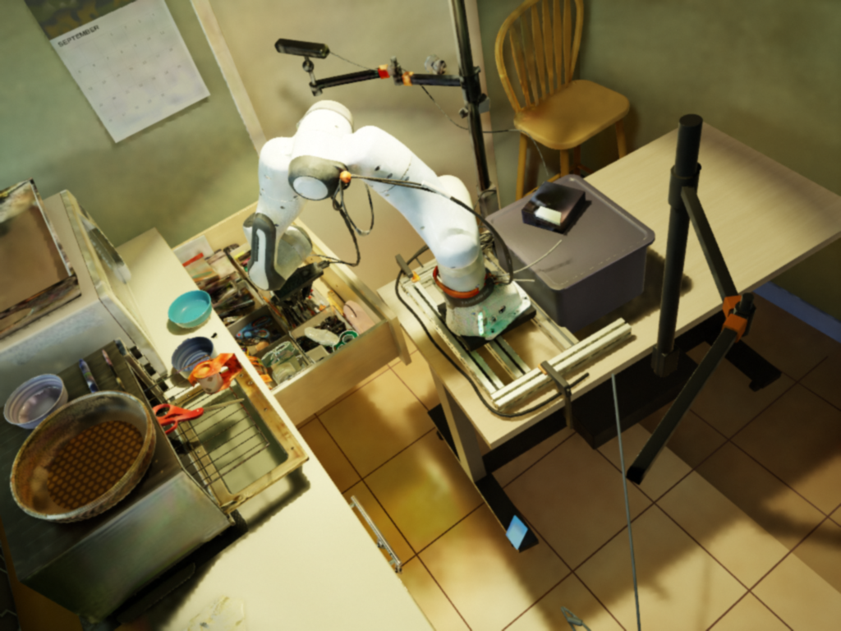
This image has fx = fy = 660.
(1) Hey, how wide's the turquoise bowl located at (x=186, y=315)?
Solution: 0.12 m
(2) If you measured from the camera, would the open drawer located at (x=334, y=371) or the wooden chair be closer?
Solution: the open drawer
